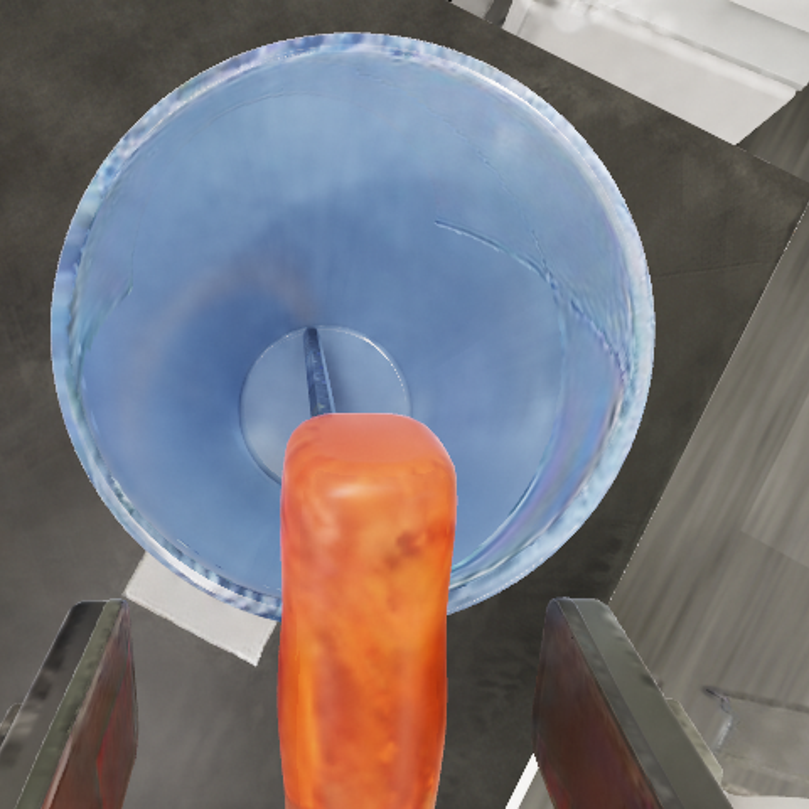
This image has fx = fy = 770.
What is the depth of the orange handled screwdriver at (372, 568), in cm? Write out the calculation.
Actual size ≈ 1.7 cm
Edge pixels: (281, 567), (451, 570)
Apparent size = √((451 - 281)² + (570 - 567)²) = 170 px
Depth = focal length × actual size / apparent size = 770 × 1.7 / 170 = 7.7 cm
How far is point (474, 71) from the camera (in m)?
0.119
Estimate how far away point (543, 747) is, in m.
0.090
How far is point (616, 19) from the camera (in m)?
1.111
